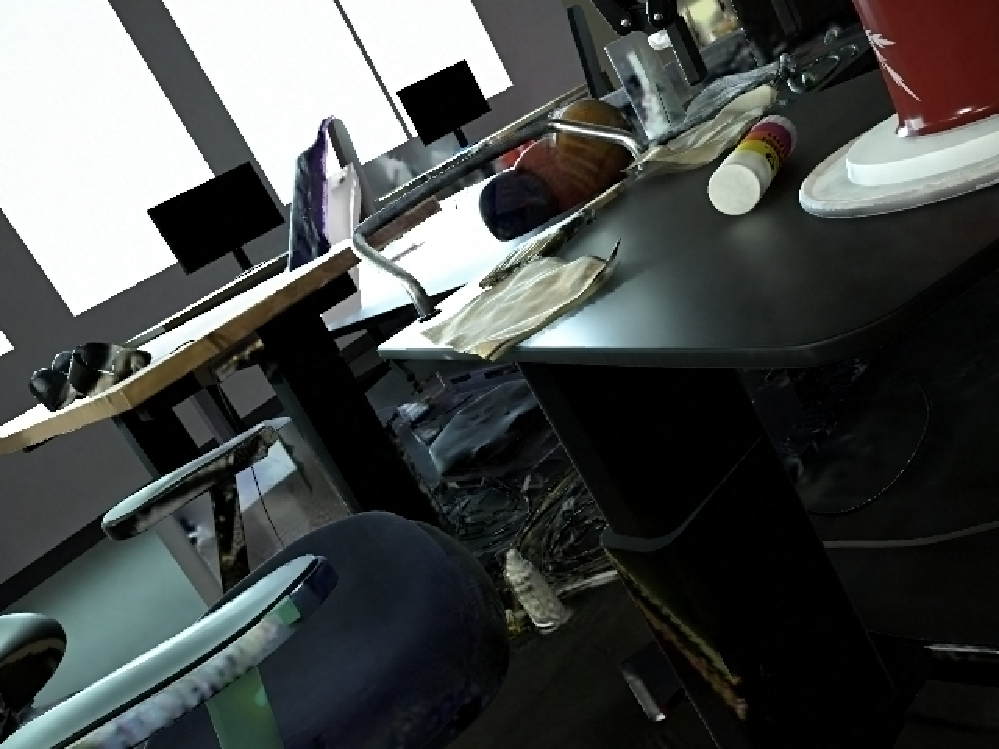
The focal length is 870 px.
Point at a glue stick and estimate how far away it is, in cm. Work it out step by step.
Location: (776, 138)
Edges: (751, 129), (788, 156)
Span in the image = sqrt((788 - 751)**2 + (156 - 129)**2) = 46 px
Real span ~ 2.8 cm
Distance = focal length * real span / span in the image = 870 * 2.8 / 46 = 53.0 cm
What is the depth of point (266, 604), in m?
0.56
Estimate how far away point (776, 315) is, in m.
0.33
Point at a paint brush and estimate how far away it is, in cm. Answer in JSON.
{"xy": [558, 236], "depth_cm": 68.0}
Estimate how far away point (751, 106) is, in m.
0.81
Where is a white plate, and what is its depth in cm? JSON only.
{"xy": [860, 188], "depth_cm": 41.5}
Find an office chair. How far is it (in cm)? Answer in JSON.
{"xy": [378, 665], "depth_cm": 65.2}
